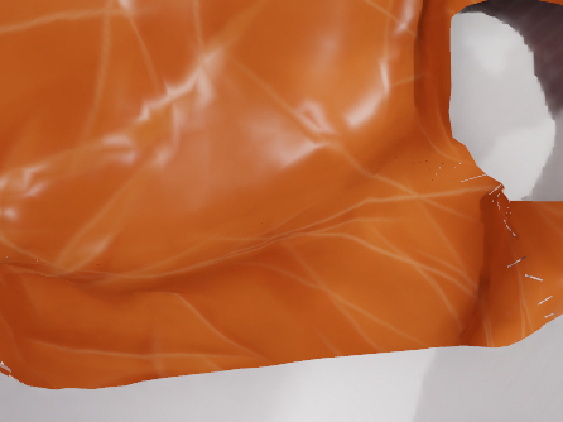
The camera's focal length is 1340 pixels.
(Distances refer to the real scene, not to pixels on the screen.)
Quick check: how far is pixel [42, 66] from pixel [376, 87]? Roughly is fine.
0.08 meters
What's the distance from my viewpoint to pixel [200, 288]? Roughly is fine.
0.29 meters
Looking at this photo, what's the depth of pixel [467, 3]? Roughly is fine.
0.29 meters
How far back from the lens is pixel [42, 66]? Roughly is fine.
0.31 meters
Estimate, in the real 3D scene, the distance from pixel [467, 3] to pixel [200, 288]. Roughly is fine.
0.08 meters
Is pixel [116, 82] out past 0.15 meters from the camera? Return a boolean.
true
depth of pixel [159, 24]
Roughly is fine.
0.31 meters
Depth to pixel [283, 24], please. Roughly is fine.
0.30 meters
